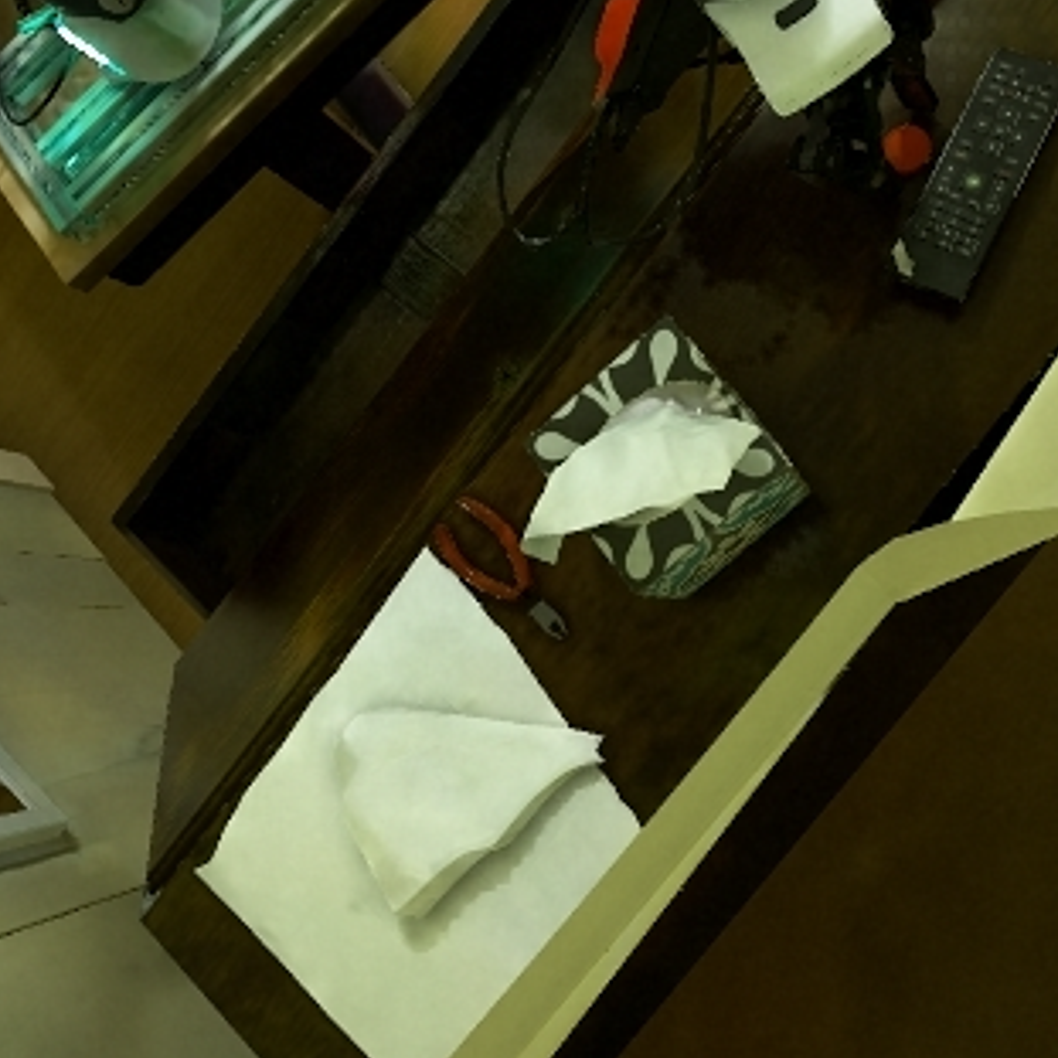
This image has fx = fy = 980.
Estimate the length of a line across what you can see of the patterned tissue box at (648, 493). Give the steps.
Physical size ~ 13.8 cm
Opposite edges: (569, 401), (714, 571)
Size in the image = sqrt((714 - 569)**2 + (571 - 401)**2) = 223 px
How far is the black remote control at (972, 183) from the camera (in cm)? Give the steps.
Physical size ~ 16.6 cm
Opposite edges: (920, 289), (1037, 57)
Size in the image = sqrt((1037 - 920)**2 + (289 - 57)**2) = 260 px
Distance from the camera = focal length * physical size / size in the image = 980 * 16.6 / 260 = 62.6 cm
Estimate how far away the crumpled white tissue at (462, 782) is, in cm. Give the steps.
Physical size ~ 12.7 cm
Opposite edges: (400, 708), (510, 839)
Size in the image = sqrt((510 - 400)**2 + (839 - 708)**2) = 171 px
Distance from the camera = focal length * physical size / size in the image = 980 * 12.7 / 171 = 72.8 cm
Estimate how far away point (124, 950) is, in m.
1.30
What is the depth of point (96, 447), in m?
2.09
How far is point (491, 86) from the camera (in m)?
1.13
